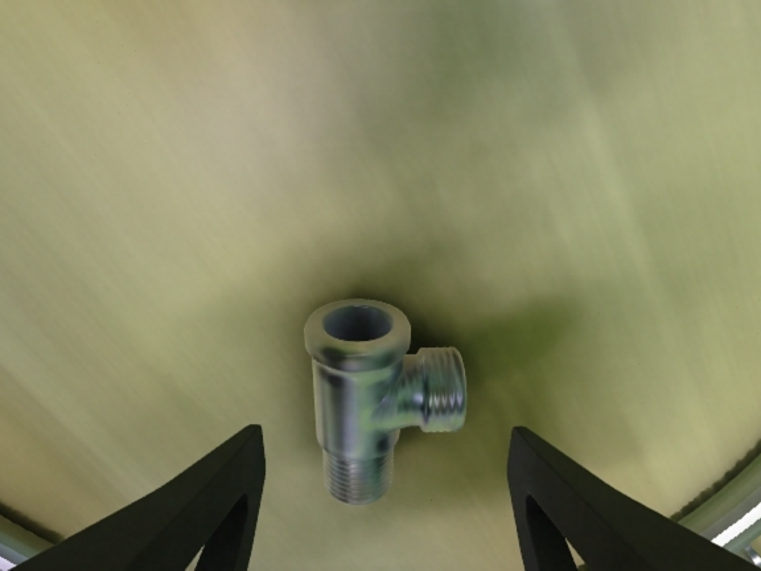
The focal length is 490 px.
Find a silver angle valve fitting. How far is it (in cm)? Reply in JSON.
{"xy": [374, 370], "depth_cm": 11.3}
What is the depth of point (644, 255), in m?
0.128
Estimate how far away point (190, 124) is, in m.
0.115
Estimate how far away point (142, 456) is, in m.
0.155
